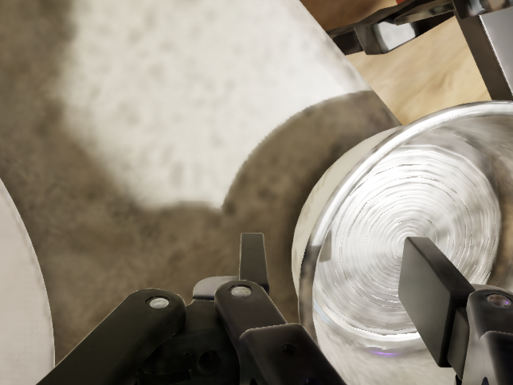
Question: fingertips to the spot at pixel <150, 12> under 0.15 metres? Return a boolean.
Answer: True

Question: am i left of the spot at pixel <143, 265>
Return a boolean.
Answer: False

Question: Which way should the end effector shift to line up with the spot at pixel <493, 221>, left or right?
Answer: Right.

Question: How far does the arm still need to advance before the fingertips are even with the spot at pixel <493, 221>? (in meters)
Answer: 0.044 metres.

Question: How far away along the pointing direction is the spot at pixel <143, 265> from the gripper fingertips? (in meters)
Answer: 0.018 metres.

